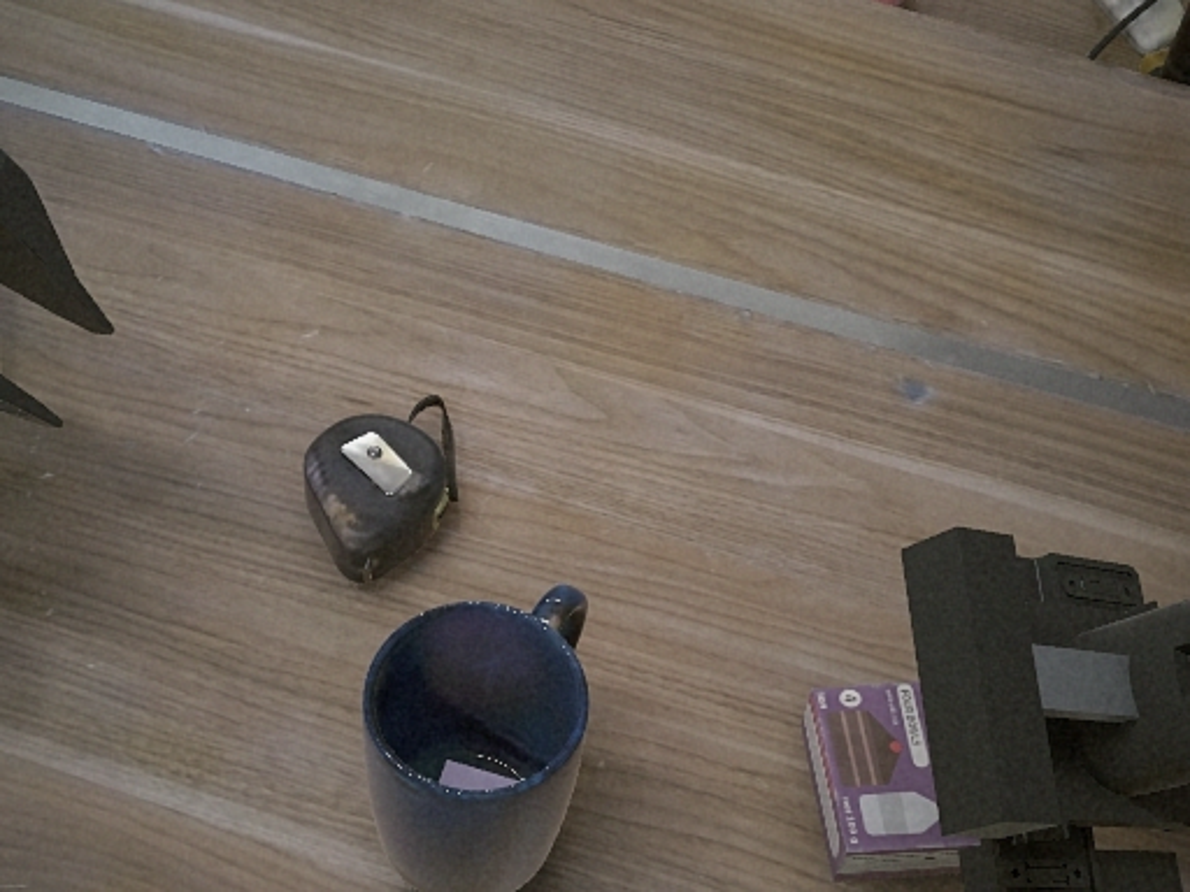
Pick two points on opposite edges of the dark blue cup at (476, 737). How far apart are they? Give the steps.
Real size: about 7.9 cm
Opposite edges: (363, 737), (585, 737)
Apparent size = 585 - 363 = 222 px
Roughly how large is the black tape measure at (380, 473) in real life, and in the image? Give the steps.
Real size: about 7.0 cm
Opposite edges: (365, 414), (404, 561)
Apparent size = sqrt((404 - 365)^2 + (561 - 414)^2) = 152 px
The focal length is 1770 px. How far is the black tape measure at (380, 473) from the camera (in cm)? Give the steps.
Depth = focal length * real size / apparent size = 1770 * 7.0 / 152 = 81.5 cm
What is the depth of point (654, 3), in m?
1.055
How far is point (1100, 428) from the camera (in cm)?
88.3
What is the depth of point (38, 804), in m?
0.710
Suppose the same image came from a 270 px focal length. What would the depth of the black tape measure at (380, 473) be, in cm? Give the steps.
Depth = focal length * real size / apparent size = 270 * 7.0 / 152 = 12.4 cm
